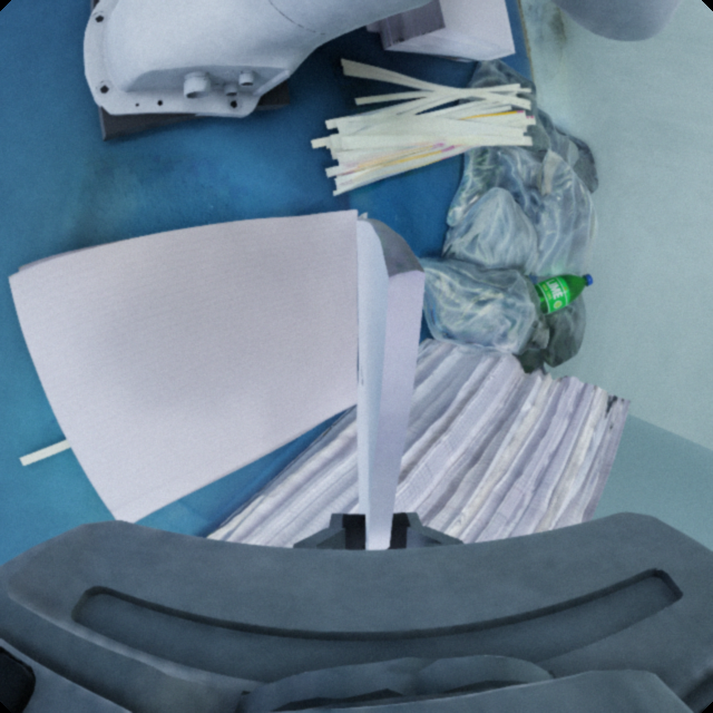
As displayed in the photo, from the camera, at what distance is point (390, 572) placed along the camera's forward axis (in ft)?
0.250

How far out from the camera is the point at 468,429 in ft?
1.683

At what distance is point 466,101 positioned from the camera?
53.7 centimetres

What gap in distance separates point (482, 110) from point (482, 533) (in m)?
0.753

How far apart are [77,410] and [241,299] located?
0.206 meters

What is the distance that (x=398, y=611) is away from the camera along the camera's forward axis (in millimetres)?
60

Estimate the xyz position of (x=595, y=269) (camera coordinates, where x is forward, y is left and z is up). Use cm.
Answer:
(104.1, -89.9, 32.9)

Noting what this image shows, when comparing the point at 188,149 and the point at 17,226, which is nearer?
the point at 17,226

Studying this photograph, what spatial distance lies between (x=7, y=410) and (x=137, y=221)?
9.35 inches

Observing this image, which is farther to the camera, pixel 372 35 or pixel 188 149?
pixel 372 35

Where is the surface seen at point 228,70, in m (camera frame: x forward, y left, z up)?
(0.200, 0.106, 0.237)

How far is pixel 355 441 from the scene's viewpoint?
0.540 m

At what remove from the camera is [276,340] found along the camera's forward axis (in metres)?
0.401

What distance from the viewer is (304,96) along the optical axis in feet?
1.112

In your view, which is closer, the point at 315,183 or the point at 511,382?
the point at 315,183

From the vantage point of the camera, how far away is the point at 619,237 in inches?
35.43

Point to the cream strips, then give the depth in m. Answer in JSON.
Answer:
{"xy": [350, 72], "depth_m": 0.350}

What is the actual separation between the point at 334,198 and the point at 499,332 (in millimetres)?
346
